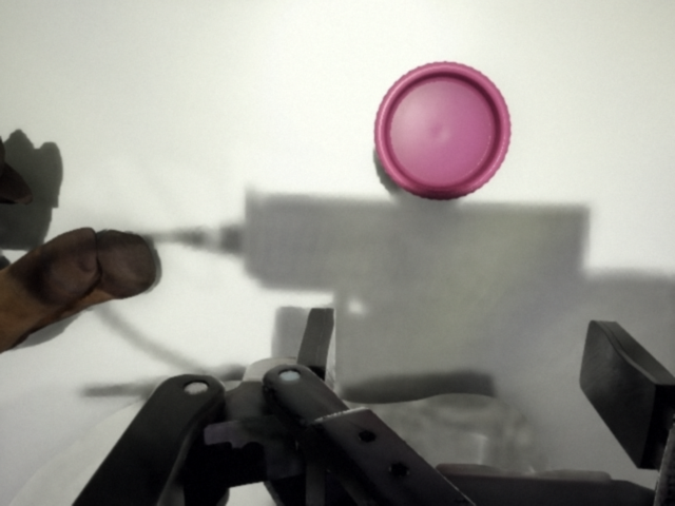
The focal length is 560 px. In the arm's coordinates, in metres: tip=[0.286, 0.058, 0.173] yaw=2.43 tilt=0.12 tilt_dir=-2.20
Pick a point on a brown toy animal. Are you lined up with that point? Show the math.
Brown toy animal: pixel (39, 293)
Spot straight below the gripper: (420, 259)
Gap right in the image ≈ -0.165 m
Gap up in the image ≈ -0.012 m
Image right, in the arm's axes = (cos(yaw), sin(yaw)) = (cos(2.43), sin(2.43)) = (-0.757, 0.653)
Image up, in the arm's axes = (-sin(yaw), cos(yaw)) = (-0.653, -0.757)
Move = gap right × image right + gap up × image up = -0.165 × (-0.757, 0.653) + (-0.012) × (-0.653, -0.757) = (0.133, -0.099) m
New position = tip + move = (0.286, 0.058) + (0.133, -0.099) = (0.419, -0.041) m
Distance to move = √(0.133² + (-0.099)²) = 0.166 m
Lined up (within 0.02 m)? 0.166 ≥ 0.02, so no
